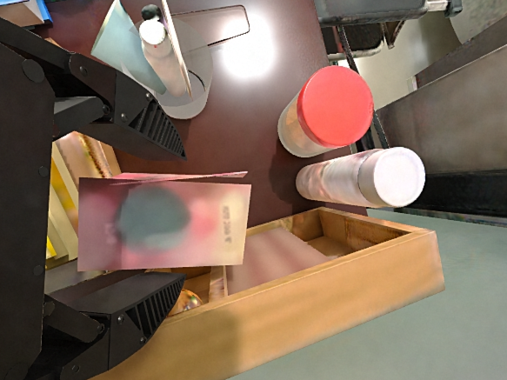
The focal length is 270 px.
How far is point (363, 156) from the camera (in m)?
0.204
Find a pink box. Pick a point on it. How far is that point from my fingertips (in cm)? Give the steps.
Where the fingertips would meet: pixel (174, 216), depth ~ 18.0 cm
Pink box: pixel (194, 230), depth ~ 16.1 cm
Ahead = object depth - fingertip depth = 16.1 - 18.0 = -1.9 cm
Right of the fingertips ~ 1.9 cm
Down from the fingertips ~ 0.8 cm
Distance = sqrt(ahead**2 + right**2 + down**2) = sqrt((-1.9)**2 + 1.9**2 + 0.8**2) = 2.8 cm
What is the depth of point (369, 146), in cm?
50.6
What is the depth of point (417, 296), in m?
0.176
